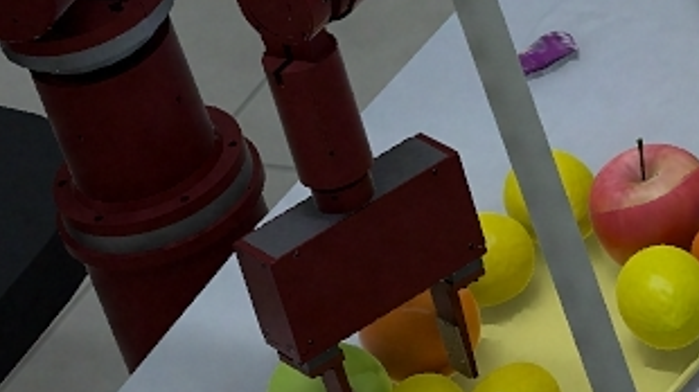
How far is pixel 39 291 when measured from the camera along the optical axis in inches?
196.68

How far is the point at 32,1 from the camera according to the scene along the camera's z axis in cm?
442.0

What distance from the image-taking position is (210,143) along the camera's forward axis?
456.8 centimetres

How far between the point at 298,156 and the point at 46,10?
42.4cm

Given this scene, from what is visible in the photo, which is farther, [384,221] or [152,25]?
[152,25]

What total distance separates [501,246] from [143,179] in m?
0.371

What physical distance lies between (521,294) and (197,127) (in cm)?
35.3

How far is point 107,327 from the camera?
5.769 m

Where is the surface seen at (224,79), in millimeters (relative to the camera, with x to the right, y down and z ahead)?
(-111, -103, 6032)

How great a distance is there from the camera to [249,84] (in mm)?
6013

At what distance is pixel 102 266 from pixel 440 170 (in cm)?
53.7

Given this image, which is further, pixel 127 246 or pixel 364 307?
pixel 127 246

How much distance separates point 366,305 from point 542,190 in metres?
0.604

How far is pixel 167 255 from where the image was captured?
179.01 inches

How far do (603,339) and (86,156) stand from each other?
41.22 inches

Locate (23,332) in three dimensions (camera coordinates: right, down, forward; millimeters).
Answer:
(-239, 100, 4984)

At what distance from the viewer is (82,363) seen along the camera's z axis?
5.736 metres

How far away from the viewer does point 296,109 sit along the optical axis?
13.183 ft

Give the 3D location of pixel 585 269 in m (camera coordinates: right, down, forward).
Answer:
(0.122, 0.038, 3.520)

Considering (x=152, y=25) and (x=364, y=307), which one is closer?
(x=364, y=307)

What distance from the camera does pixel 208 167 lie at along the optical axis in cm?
456.1
